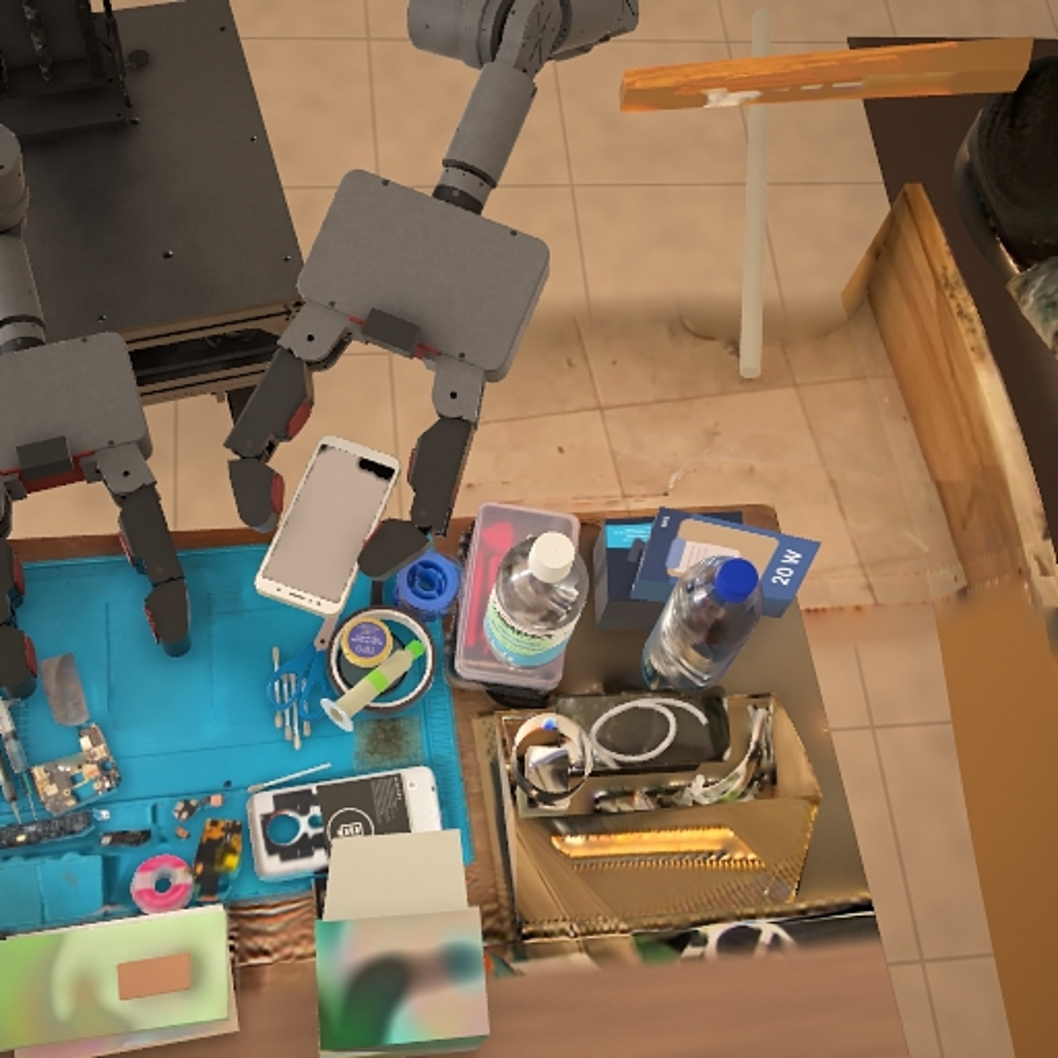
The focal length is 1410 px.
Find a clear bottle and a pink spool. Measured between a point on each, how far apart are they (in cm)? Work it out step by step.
Clear bottle: at (546, 612), depth ≈ 106.8 cm
Pink spool: at (151, 866), depth ≈ 111.4 cm
Offset in the image plane ≈ 37.1 cm
Depth offset = 111.4 - 106.8 = 4.6 cm
Straight-line distance = √(offset in the image plane² + depth offset²) = √(37.1² + 4.6²) = 37.4 cm
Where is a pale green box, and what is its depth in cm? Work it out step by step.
Pixel: (120, 986)
Opposite edges: (106, 928), (120, 1035)
Apparent span = √((120 - 106)² + (1035 - 928)²) = 108 px
True span ≈ 7.8 cm
Depth = focal length · true span / apparent span = 1410 · 7.8 / 108 = 101.8 cm
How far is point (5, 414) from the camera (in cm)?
121.9
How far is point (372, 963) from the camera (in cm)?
100.4
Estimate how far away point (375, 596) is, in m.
1.24
